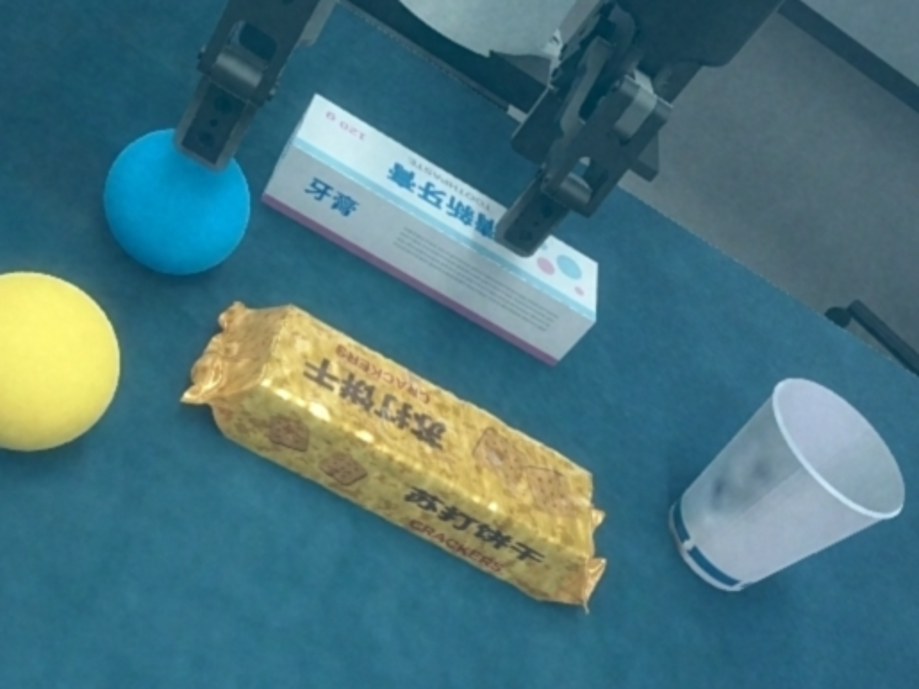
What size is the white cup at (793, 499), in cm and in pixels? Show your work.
Actual size ≈ 11.3 cm
Opposite edges: (718, 587), (865, 418)
Size in pixels = √((865 - 718)² + (587 - 418)²) = 224 px
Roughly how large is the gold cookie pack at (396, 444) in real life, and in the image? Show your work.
Actual size ≈ 18.5 cm
Opposite edges: (208, 343), (594, 551)
Size in pixels = √((594 - 208)² + (551 - 343)²) = 438 px
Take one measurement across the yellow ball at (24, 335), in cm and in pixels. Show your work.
Actual size ≈ 6.0 cm
Opposite edges: (24, 273), (24, 451)
Size in pixels = 451 - 273 = 178 px
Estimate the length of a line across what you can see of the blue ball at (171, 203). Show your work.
Actual size ≈ 6.0 cm
Opposite edges: (109, 173), (240, 237)
Size in pixels = √((240 - 109)² + (237 - 173)²) = 146 px
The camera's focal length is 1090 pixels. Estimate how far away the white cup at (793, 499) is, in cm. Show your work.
Distance = focal length · actual size / size in pixels = 1090 · 11.3 / 224 = 55.0 cm
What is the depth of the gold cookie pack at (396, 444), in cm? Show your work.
Distance = focal length · actual size / size in pixels = 1090 · 18.5 / 438 = 46.0 cm
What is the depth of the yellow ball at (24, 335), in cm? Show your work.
Distance = focal length · actual size / size in pixels = 1090 · 6.0 / 178 = 36.7 cm
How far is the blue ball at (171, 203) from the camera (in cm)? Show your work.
Distance = focal length · actual size / size in pixels = 1090 · 6.0 / 146 = 44.8 cm
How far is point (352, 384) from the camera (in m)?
0.452
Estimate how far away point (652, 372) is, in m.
0.655
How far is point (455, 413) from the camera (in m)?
0.475
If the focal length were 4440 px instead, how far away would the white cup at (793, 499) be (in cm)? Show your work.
Distance = focal length · actual size / size in pixels = 4440 · 11.3 / 224 = 224.0 cm
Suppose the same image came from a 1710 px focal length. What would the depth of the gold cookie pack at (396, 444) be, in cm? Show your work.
Distance = focal length · actual size / size in pixels = 1710 · 18.5 / 438 = 72.2 cm
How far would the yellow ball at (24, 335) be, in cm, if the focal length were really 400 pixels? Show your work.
Distance = focal length · actual size / size in pixels = 400 · 6.0 / 178 = 13.5 cm
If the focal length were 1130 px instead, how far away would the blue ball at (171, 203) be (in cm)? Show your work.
Distance = focal length · actual size / size in pixels = 1130 · 6.0 / 146 = 46.4 cm
